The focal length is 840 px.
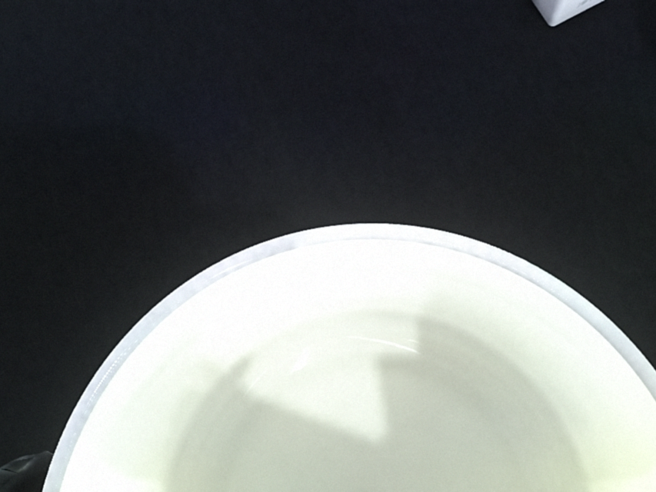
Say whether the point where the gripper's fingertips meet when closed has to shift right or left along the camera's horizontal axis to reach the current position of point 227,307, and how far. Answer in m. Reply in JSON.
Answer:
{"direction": "left", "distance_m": 0.022}

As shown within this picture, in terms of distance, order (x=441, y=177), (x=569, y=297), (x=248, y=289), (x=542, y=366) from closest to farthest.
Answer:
(x=569, y=297) → (x=248, y=289) → (x=542, y=366) → (x=441, y=177)

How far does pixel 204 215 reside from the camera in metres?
0.235

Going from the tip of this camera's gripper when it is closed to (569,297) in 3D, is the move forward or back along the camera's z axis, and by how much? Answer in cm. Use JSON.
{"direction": "back", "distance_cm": 1.7}

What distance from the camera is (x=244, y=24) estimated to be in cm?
24.9

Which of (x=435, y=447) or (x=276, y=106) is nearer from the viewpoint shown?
(x=435, y=447)

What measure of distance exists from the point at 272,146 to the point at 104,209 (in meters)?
0.051

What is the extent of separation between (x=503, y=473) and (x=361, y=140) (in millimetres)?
103

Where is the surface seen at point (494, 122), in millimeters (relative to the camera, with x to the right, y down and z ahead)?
(47, -34, 236)

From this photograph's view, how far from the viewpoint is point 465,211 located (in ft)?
0.755

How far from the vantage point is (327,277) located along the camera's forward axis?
144mm

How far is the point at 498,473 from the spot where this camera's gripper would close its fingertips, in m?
0.065

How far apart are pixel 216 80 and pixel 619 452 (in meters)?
0.156

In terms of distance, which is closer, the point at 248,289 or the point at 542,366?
the point at 248,289

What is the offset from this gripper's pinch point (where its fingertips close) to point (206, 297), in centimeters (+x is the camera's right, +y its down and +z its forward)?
(-2.2, -3.1, -0.6)

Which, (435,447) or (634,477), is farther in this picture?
(435,447)

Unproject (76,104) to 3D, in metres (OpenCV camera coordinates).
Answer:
(-0.074, -0.042, 0.247)

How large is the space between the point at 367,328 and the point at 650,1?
0.447ft

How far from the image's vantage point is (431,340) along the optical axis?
7.02 inches

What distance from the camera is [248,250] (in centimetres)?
10.4

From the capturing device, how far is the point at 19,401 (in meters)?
0.225

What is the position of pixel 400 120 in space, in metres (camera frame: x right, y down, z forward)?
(0.020, -0.035, 0.238)

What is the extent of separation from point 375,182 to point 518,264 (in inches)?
5.30

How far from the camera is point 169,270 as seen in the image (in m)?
0.232

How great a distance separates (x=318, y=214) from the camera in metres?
0.233

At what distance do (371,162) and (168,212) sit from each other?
2.31 inches

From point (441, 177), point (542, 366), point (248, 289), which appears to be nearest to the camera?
point (248, 289)
